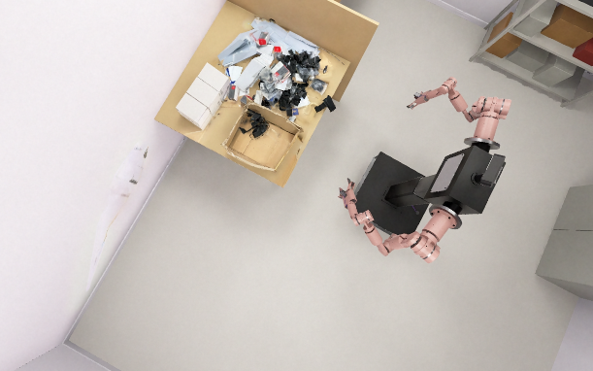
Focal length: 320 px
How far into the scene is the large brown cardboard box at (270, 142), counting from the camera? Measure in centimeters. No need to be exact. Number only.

228

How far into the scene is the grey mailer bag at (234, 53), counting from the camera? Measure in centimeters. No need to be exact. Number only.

230

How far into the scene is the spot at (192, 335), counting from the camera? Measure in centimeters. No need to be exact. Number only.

281

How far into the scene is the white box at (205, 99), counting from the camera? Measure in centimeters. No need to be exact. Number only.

213

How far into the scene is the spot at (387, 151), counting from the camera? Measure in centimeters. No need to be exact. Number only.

310

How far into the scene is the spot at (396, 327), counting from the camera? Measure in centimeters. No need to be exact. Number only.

292

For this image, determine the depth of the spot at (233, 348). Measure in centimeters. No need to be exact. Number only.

282

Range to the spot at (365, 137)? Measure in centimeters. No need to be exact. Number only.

310

